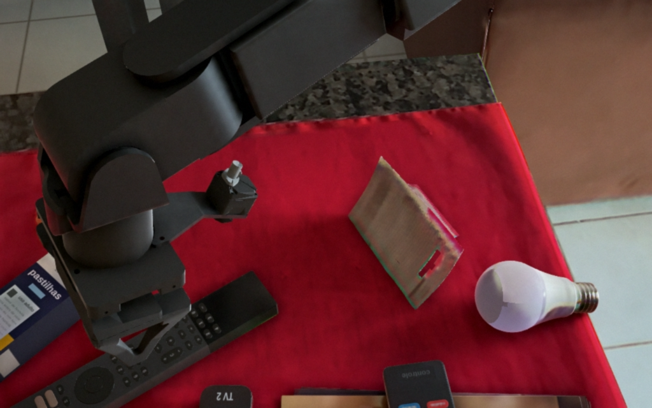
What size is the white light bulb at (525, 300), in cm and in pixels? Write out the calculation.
Real span ≈ 8.3 cm
Opposite edges: (476, 286), (571, 313)
Apparent span = sqrt((571 - 476)^2 + (313 - 286)^2) = 99 px
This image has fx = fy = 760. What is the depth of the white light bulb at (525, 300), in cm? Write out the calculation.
Depth = focal length * real span / apparent span = 760 * 8.3 / 99 = 63.7 cm
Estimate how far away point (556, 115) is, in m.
1.46
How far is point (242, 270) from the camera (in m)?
0.68
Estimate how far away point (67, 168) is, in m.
0.41
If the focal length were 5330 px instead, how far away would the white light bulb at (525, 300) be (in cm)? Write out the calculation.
Depth = focal length * real span / apparent span = 5330 * 8.3 / 99 = 446.9 cm
